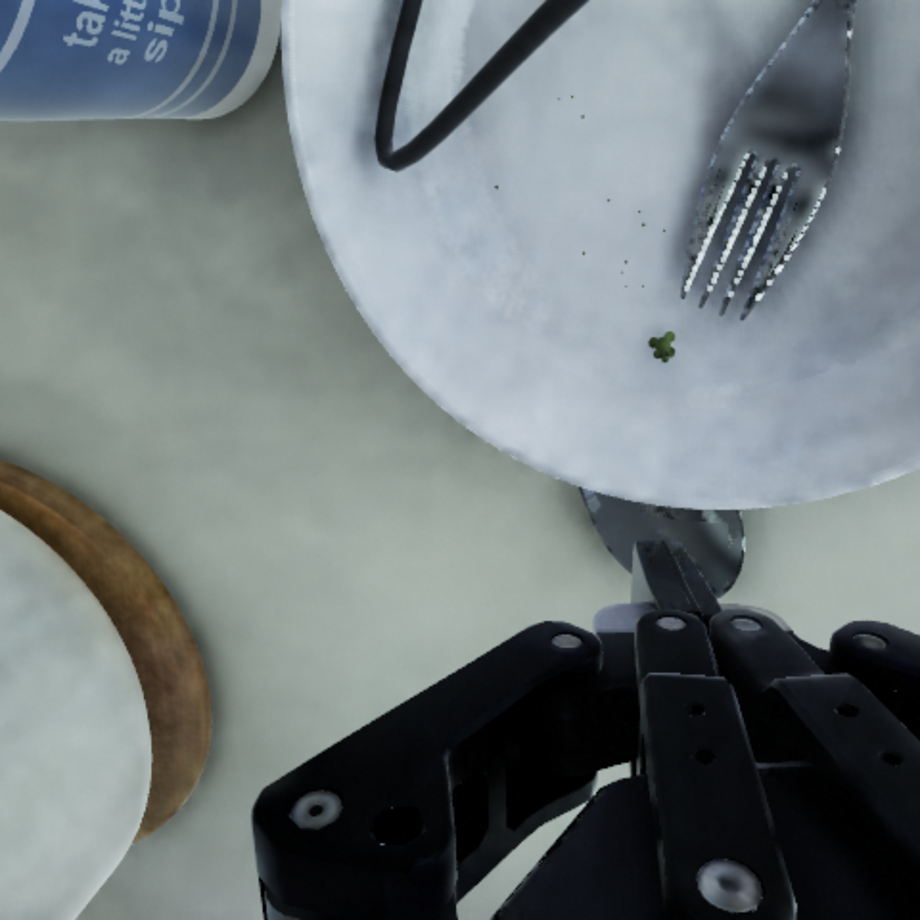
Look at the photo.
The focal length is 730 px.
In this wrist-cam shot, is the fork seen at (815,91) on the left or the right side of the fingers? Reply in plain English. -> The answer is right.
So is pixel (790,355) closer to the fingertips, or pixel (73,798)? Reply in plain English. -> closer: pixel (790,355)
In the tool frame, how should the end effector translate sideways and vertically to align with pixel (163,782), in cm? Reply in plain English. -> You'd move 17.3cm left and 13.2cm down.
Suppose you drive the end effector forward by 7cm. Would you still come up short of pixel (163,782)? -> yes
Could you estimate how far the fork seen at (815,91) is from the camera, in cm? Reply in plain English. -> Maybe 16.0cm.
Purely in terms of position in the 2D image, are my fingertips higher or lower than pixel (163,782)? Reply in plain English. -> In the 2D image, the fingertips appear higher than pixel (163,782).
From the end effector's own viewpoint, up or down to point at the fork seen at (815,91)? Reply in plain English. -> It's up.
